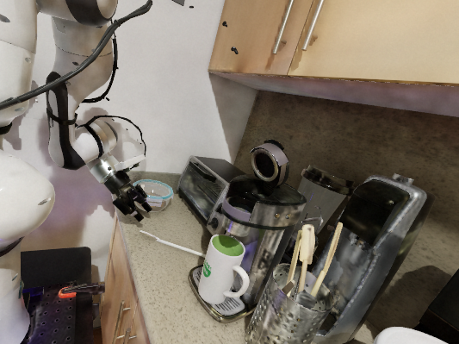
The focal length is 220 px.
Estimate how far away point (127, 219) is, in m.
0.794
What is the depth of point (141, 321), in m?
0.598
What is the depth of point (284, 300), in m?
0.401
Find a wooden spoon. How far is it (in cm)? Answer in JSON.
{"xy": [318, 281], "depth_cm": 45.5}
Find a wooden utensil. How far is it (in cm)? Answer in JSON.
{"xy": [298, 240], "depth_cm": 48.4}
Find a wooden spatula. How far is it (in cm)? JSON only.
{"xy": [307, 257], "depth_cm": 47.9}
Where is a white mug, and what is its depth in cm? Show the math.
Position in the image: (213, 273)
Opposite edges: (219, 303), (234, 238)
Size in pixels = √((234 − 219)² + (303 − 238)²) = 67 px
Physical size ≈ 15.7 cm
Depth = focal length × physical size / size in pixels = 220 × 15.7 / 67 = 51.6 cm
